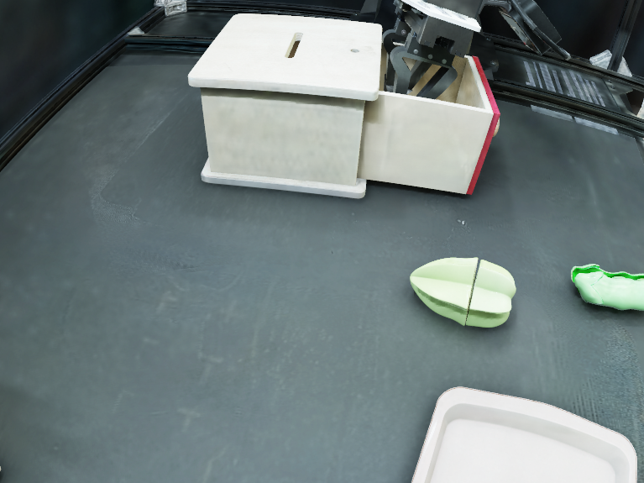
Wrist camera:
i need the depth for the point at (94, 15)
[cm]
approximately 59.8 cm
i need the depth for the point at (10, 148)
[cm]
approximately 46.6 cm
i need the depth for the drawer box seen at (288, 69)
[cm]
approximately 38.0 cm
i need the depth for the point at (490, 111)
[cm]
approximately 38.4 cm
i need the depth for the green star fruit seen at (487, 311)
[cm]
approximately 32.2 cm
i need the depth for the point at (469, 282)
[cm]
approximately 33.2 cm
